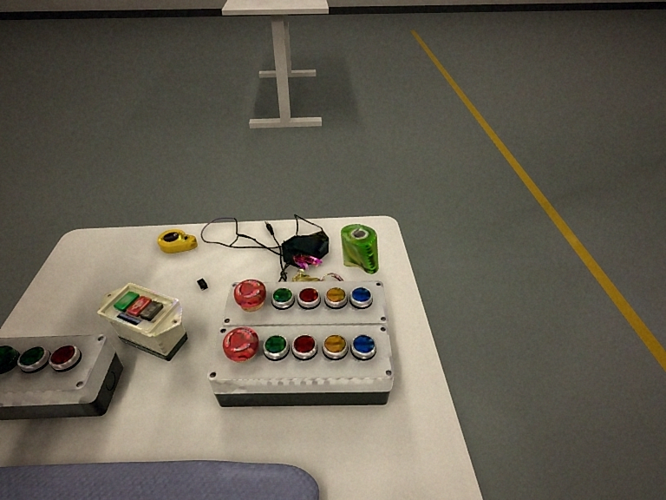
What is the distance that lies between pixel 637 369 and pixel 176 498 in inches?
62.24

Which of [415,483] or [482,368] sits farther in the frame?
[482,368]

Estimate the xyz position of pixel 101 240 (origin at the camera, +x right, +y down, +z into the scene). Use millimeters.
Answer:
(-405, -16, 699)

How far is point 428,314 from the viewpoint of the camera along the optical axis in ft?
5.118

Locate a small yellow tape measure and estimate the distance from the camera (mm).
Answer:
(169, 240), 672 mm

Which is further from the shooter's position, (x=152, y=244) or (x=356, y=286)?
(x=152, y=244)

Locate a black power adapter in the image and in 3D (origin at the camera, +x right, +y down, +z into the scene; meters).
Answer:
(315,249), at (-0.029, -0.001, 0.649)

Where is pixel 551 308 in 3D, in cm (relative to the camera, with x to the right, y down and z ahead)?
(86.2, 23.1, 158.3)

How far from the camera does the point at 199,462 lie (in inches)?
15.46

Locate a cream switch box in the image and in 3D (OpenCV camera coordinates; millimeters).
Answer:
(127, 309), at (-251, 73, 490)

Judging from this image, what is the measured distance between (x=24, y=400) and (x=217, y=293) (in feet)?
0.835

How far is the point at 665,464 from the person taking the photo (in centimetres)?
115.3

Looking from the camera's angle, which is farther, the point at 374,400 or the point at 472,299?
the point at 472,299

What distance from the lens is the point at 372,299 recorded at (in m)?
0.510

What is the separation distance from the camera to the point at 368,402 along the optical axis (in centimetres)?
47.0

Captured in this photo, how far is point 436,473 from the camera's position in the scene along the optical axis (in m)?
0.421

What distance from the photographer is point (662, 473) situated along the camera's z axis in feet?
3.728

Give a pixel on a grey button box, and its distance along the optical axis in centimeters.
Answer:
(270, 361), 44.7 centimeters

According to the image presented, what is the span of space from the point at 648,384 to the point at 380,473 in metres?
1.378

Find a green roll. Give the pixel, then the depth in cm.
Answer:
(362,237), 60.0 cm

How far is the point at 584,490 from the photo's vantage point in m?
1.105

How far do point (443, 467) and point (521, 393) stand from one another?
3.446ft
